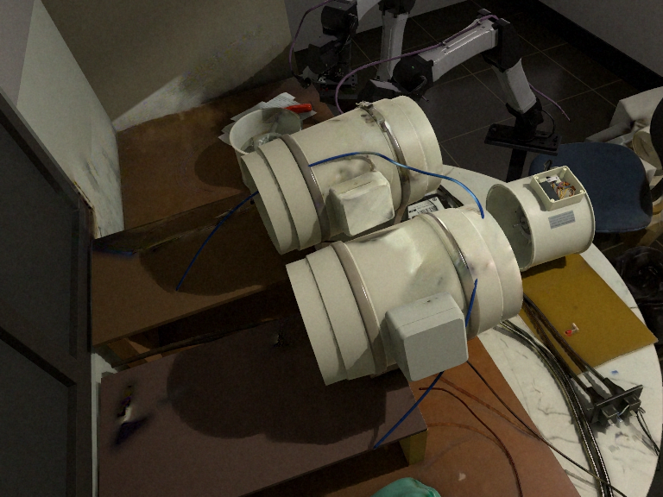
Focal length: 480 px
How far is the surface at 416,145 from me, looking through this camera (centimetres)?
81.7
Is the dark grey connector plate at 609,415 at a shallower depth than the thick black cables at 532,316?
Yes
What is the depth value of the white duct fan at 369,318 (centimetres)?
63.8
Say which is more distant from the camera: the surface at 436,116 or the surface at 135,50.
surface at 436,116
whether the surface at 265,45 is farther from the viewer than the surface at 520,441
Yes
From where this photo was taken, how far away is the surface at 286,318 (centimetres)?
90.4
